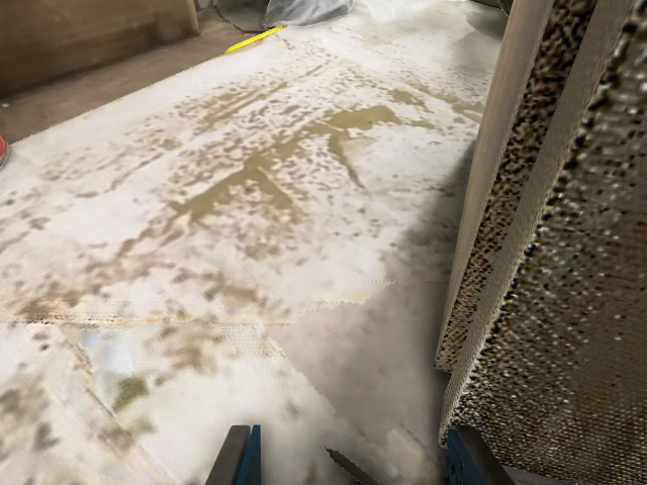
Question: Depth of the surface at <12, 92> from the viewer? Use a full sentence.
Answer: The range from the camera to the surface at <12, 92> is 34.2 cm.

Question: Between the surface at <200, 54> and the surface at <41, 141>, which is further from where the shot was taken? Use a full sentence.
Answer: Of the pair the surface at <41, 141> and the surface at <200, 54>, the one farther out is the surface at <200, 54>.

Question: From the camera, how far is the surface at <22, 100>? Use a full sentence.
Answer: The picture puts the surface at <22, 100> at a depth of 33.9 cm.

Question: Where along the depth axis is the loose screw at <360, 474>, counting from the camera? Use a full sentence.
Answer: The loose screw at <360, 474> is at a depth of 14.2 cm.

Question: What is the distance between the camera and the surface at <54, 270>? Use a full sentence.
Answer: Relative to the camera, the surface at <54, 270> sits at a depth of 20.6 cm.

